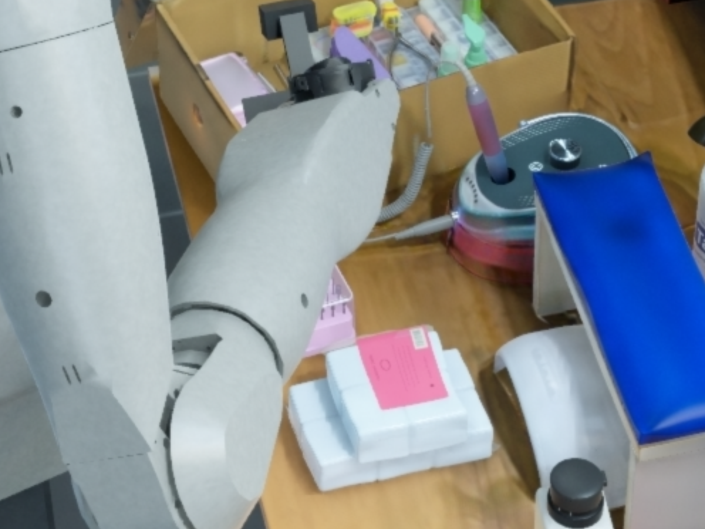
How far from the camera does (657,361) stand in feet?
7.227

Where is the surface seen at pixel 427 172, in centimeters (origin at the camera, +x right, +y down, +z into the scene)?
(6.9, -8.5, 259.2)

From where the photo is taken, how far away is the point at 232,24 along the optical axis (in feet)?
8.719

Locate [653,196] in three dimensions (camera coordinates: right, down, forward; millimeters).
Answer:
(252, -57, 2352)

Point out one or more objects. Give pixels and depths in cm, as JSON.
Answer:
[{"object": "white cotton pad pack", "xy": [391, 380], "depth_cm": 231.8}, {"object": "blue cushion stand", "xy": [651, 305], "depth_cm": 224.7}]

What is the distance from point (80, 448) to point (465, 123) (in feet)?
3.057

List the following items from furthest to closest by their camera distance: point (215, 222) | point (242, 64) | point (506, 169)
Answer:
point (242, 64)
point (506, 169)
point (215, 222)

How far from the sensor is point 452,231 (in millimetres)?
2506

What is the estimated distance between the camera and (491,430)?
2.325 metres

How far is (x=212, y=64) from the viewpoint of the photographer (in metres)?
2.654

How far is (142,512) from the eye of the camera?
68.01 inches

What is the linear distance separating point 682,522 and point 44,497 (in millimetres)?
534

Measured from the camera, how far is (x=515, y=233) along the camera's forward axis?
2.460m

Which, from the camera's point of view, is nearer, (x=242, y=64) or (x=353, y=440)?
(x=353, y=440)

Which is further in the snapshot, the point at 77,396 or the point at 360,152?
the point at 360,152

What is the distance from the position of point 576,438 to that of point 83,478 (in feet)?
2.162

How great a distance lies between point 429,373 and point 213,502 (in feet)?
2.012

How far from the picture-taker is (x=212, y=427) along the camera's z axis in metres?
1.734
